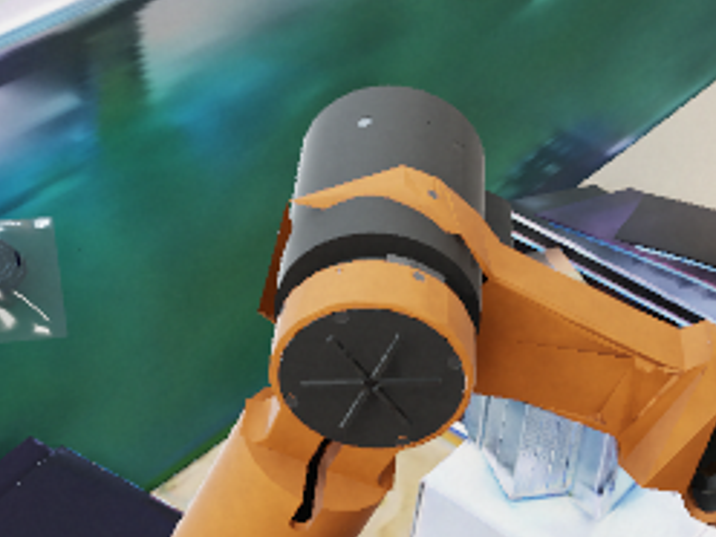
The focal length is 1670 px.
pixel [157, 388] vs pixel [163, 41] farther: pixel [163, 41]
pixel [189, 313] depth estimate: 1035 mm
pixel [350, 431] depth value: 425 mm
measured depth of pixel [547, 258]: 807 mm
